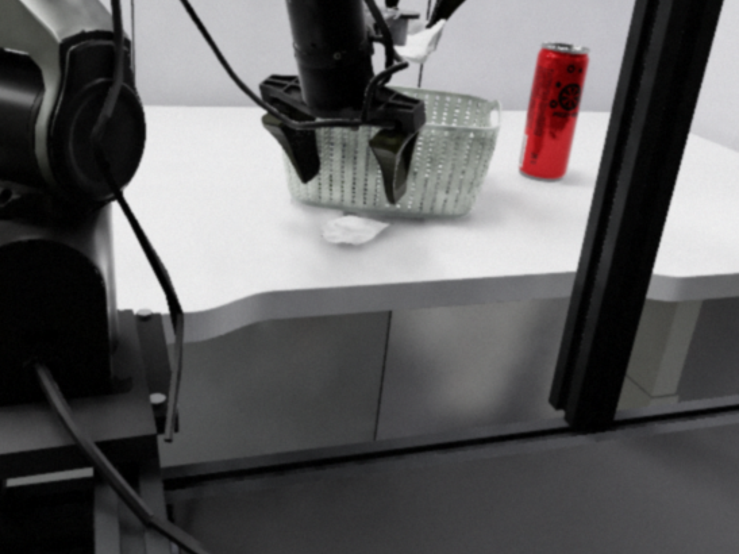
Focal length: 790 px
The camera is separated from the red drink can seen at (546, 104) by 0.869 m.
Relative to the camera, the spot at pixel (705, 365) sits at a depth of 1.212 m.
The spot at pixel (668, 499) appears at a camera distance of 0.419 m.
